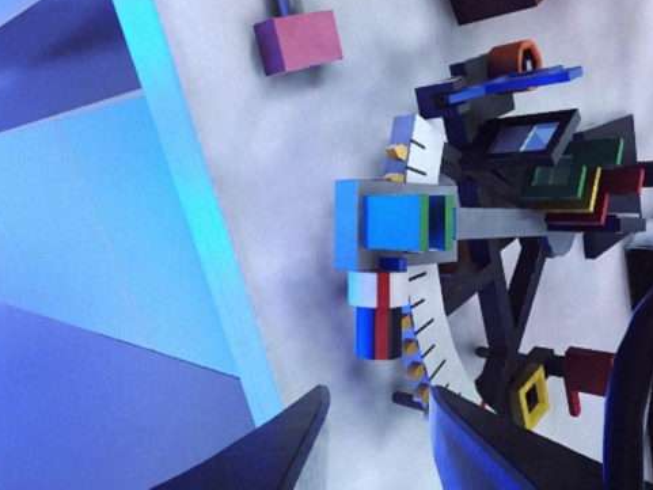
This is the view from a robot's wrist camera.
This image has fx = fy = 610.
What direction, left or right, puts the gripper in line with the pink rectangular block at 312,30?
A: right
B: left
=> B
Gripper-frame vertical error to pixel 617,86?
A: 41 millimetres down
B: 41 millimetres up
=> B
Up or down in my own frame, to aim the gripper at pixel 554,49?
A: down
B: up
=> B
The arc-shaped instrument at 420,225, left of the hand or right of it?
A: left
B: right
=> B
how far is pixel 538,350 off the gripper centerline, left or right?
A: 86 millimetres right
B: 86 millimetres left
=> A
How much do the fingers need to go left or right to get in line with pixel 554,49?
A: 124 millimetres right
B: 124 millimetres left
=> A
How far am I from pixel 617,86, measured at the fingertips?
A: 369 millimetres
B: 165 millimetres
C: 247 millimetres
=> A
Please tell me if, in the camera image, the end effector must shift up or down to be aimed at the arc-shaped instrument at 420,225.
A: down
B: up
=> B
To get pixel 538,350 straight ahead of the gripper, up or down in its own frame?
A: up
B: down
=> B
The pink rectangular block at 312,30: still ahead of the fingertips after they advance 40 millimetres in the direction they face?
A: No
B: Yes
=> B
